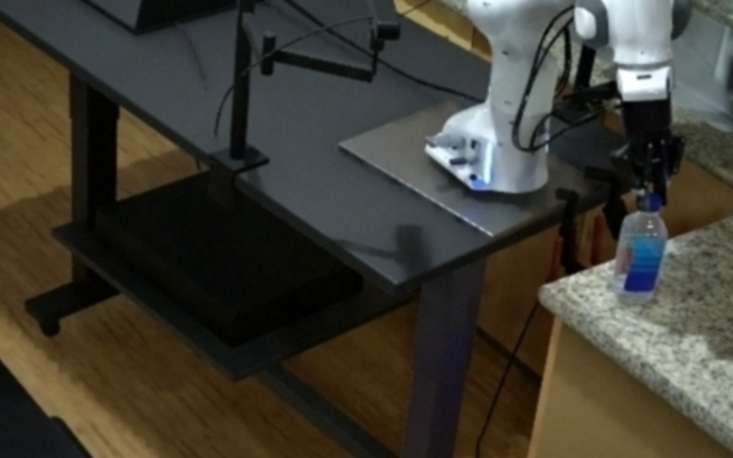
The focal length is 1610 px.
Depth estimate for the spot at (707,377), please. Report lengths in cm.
235 cm

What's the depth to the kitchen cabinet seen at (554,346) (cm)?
257 cm

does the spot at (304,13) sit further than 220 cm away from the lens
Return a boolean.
true

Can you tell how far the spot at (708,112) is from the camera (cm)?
355 cm

